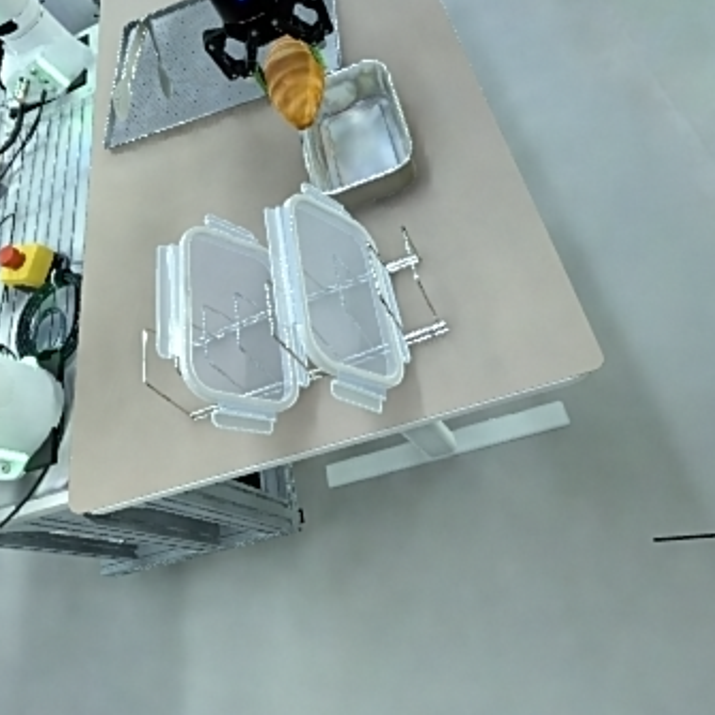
Which of the emergency stop button at (28, 267) and the surface at (316, 393) is the camera farther from? Answer: That's the emergency stop button at (28, 267).
Which object has the greater depth, the clear plastic lid at (308, 293) or the surface at (363, 94)? Answer: I think the surface at (363, 94).
At what distance from the camera does the surface at (622, 430) appear? Answer: I'd estimate 137.1 cm.
Are the camera and the surface at (526, 159) separated by more than 73 cm? (Y/N) Answer: Y
The surface at (705, 530) vs the surface at (393, 248), which is nearer the lens? Answer: I'd say the surface at (393, 248).
What is the distance between the camera and the surface at (528, 547)? Answer: Its depth is about 136.2 cm.
Between the clear plastic lid at (308, 293) and the emergency stop button at (28, 267), what's the distance? Answer: About 70.2 cm apart.
